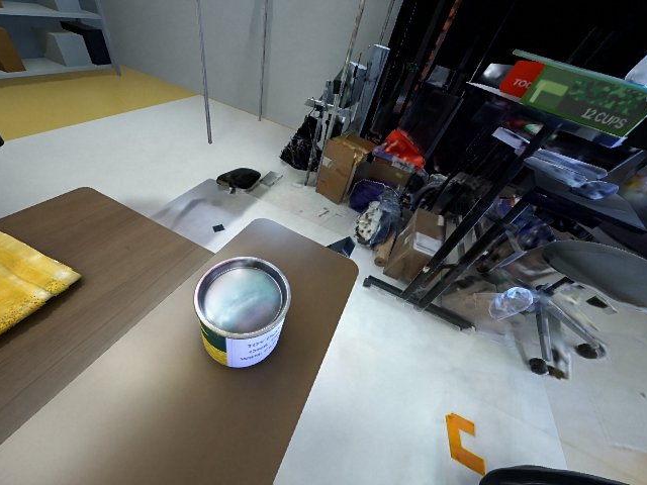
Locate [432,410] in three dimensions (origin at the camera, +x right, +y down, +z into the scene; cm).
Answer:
(42.2, 66.8, 100.4)

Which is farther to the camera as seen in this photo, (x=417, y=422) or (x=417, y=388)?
(x=417, y=388)

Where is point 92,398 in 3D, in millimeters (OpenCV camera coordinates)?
(-151, 102, 146)

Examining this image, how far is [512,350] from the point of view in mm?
1316

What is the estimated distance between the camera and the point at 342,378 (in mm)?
995

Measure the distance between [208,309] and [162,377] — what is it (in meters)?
0.063

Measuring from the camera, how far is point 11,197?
117.5 centimetres

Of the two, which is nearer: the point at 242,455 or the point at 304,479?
the point at 242,455

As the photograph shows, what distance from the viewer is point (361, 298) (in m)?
1.301

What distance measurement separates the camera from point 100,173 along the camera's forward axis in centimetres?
147.2

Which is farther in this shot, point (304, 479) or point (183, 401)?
point (304, 479)

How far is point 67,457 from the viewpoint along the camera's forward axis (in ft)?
0.413

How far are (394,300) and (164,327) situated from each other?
4.229 ft

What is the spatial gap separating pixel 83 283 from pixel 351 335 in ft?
3.325

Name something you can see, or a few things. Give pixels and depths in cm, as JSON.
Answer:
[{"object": "food can", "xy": [239, 286], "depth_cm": 17.8}]

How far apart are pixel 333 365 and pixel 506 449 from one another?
70.6 cm

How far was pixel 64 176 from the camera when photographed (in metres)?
1.375

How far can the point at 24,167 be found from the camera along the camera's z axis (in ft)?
4.416
